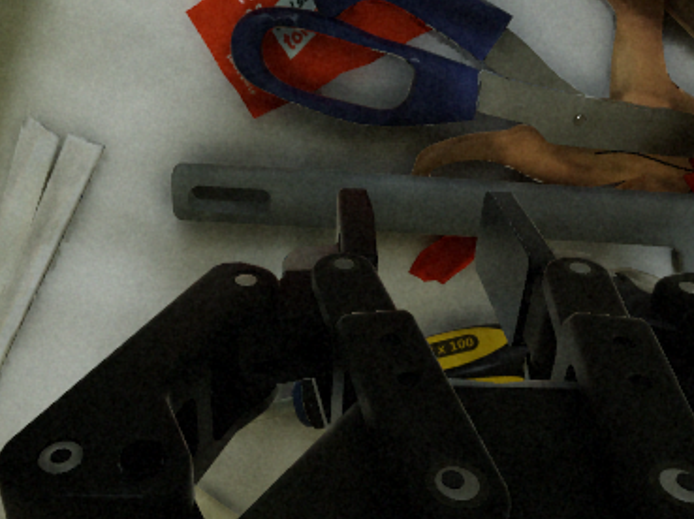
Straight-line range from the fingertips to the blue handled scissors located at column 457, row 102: 57 mm.
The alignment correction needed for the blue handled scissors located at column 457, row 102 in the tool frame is 18 mm right and 18 mm up.
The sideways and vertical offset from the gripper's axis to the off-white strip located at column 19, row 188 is 131 mm left and 17 mm down.
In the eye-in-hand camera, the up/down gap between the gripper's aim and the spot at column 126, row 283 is 58 mm down.
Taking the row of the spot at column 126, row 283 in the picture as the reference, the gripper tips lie above it.
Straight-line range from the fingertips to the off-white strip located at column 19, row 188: 147 mm.
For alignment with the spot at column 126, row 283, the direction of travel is left.
